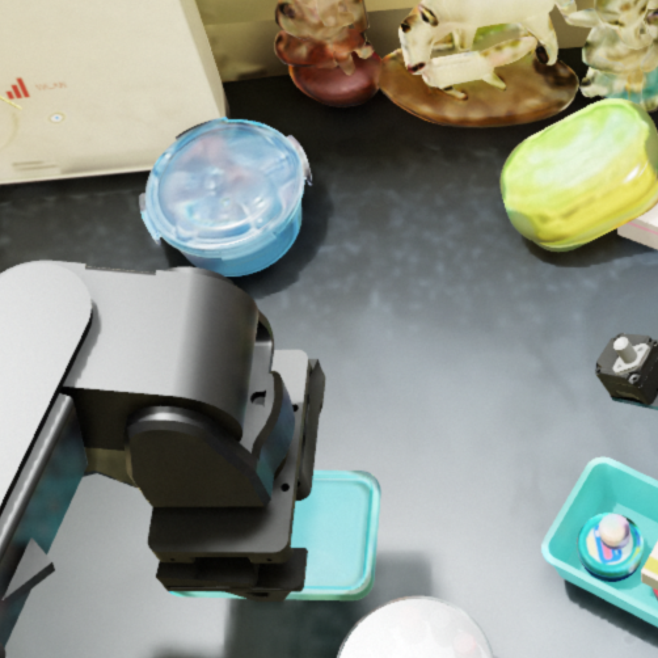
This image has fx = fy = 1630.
distance the blue plastic container at (218, 160) to the white cow figurine at (469, 37): 17.6 cm.
the blue plastic container at (218, 160) camera depth: 102.1 cm.
foreground pick, point (292, 370) vs the white cow figurine at (469, 37): Point (292, 370).
camera proximity point (51, 286) vs point (168, 100): Point (51, 286).
point (543, 77) depth value: 104.7 cm.
distance between point (543, 77) and point (168, 100): 24.1 cm.
distance camera to point (451, 87): 103.1 cm.
measured depth of point (68, 91): 102.9 cm.
